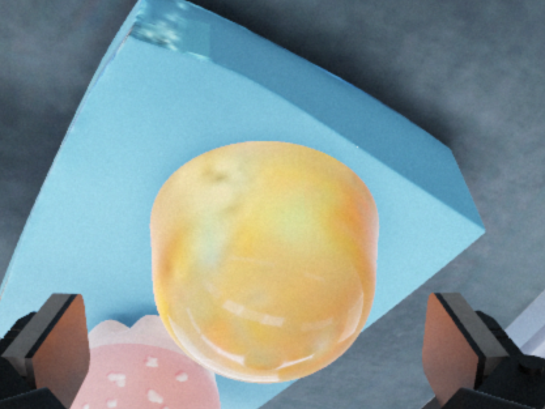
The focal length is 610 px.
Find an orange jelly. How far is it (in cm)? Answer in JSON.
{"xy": [290, 310], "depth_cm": 15.7}
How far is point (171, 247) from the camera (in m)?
0.17
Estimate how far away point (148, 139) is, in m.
0.18
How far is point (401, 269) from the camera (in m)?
0.21
